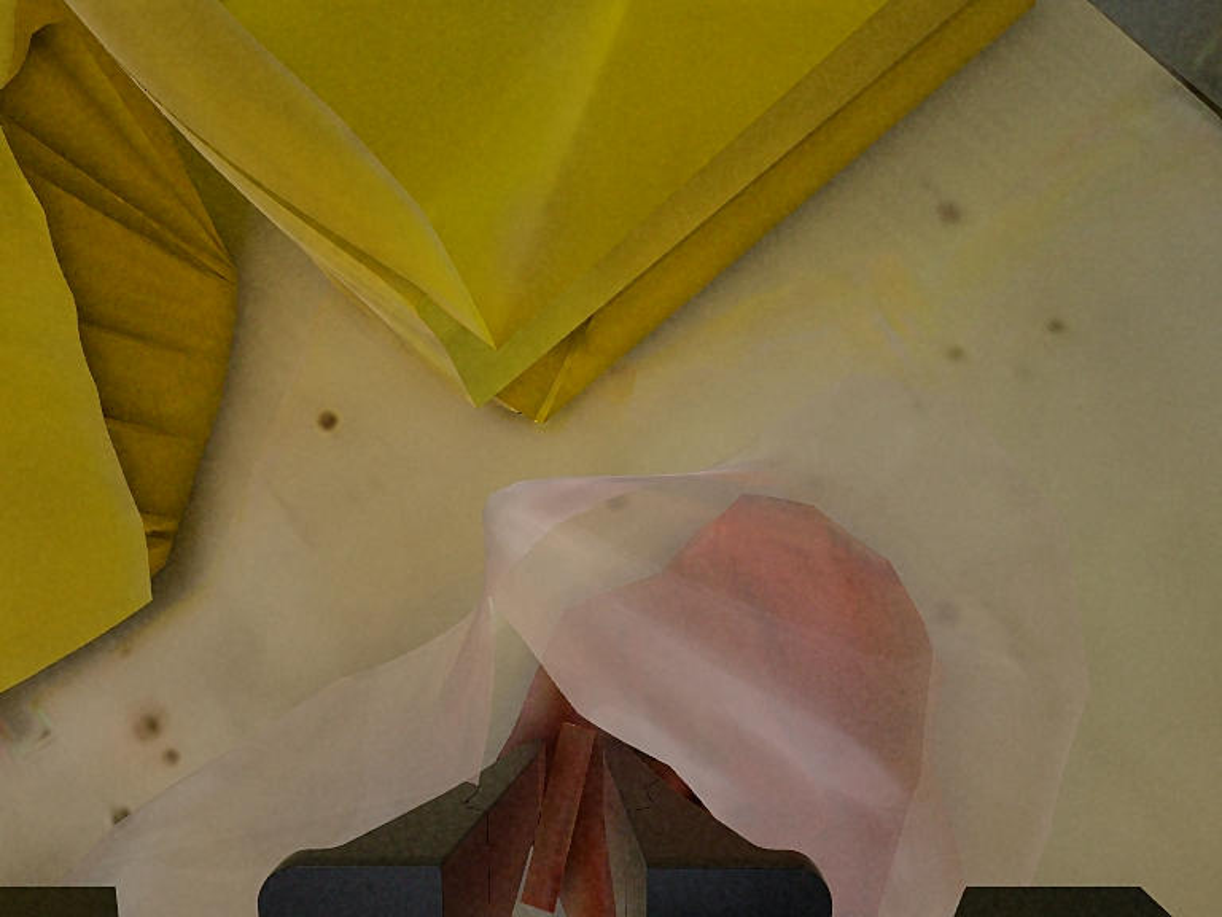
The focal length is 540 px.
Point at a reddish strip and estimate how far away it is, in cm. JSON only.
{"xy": [557, 803], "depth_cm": 15.3}
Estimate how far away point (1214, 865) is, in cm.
15.9
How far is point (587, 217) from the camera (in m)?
0.080
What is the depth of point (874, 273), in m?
0.191
